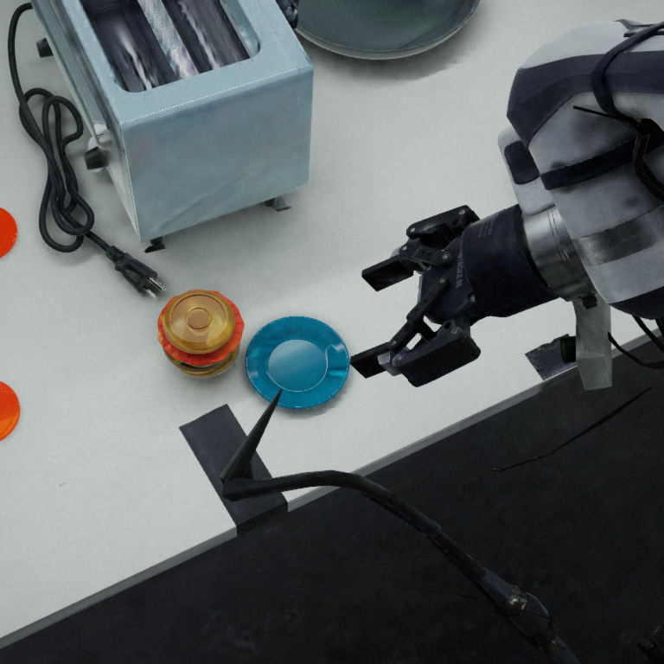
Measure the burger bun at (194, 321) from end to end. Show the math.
True span ≈ 6.5 cm
Edge pixels: (162, 321), (234, 321)
Apparent span = 234 − 162 = 72 px
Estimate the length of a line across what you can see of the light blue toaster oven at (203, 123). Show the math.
True span ≈ 20.7 cm
Edge pixels: (85, 123), (312, 123)
Apparent span = 312 − 85 = 227 px
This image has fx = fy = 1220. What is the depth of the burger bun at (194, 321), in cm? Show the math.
Depth = focal length × true span ÷ apparent span = 1220 × 6.5 ÷ 72 = 110.1 cm
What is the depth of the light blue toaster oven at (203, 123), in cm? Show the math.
Depth = focal length × true span ÷ apparent span = 1220 × 20.7 ÷ 227 = 111.3 cm
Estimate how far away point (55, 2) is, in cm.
113.9
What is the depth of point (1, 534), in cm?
106.4
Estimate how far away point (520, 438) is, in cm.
198.0
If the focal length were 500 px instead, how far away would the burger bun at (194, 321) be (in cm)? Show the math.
Depth = focal length × true span ÷ apparent span = 500 × 6.5 ÷ 72 = 45.1 cm
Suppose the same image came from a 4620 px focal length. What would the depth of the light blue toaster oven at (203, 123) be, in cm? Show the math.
Depth = focal length × true span ÷ apparent span = 4620 × 20.7 ÷ 227 = 421.3 cm
